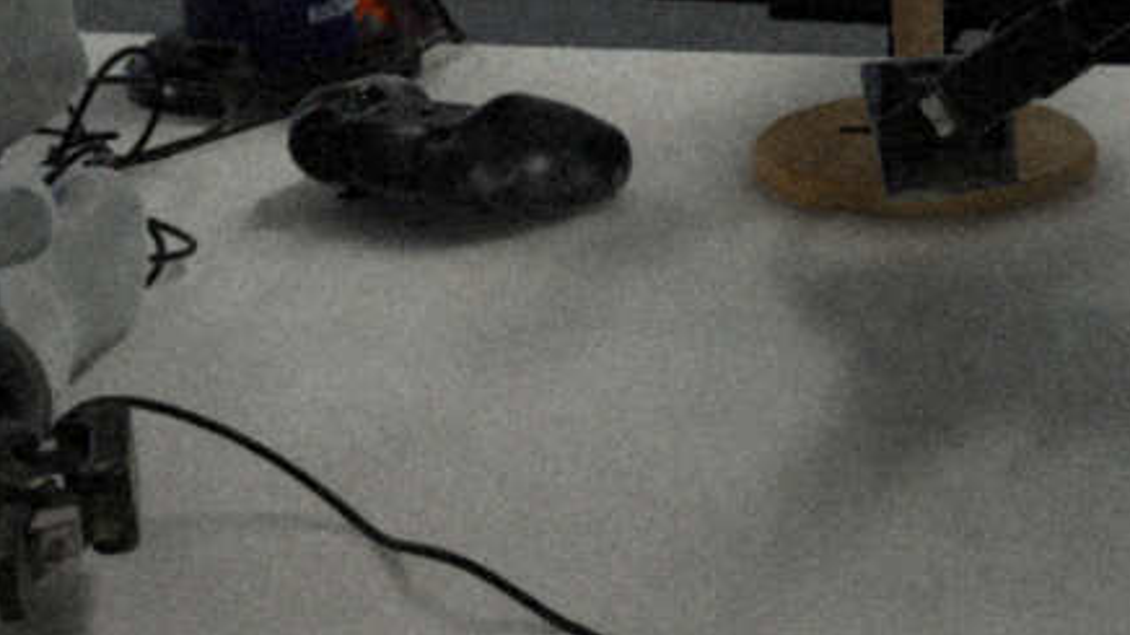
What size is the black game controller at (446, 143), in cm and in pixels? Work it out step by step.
Actual span ≈ 15.7 cm
Endpoints: (288, 130), (632, 159)
Span in pixels = √((632 − 288)² + (159 − 130)²) = 345 px
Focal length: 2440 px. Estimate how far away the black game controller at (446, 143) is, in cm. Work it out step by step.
Depth = focal length × actual span ÷ span in pixels = 2440 × 15.7 ÷ 345 = 111.0 cm
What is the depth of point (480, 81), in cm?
132.7
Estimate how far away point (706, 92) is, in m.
1.29
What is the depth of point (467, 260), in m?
1.06
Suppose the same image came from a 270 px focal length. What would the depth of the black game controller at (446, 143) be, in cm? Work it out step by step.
Depth = focal length × actual span ÷ span in pixels = 270 × 15.7 ÷ 345 = 12.3 cm
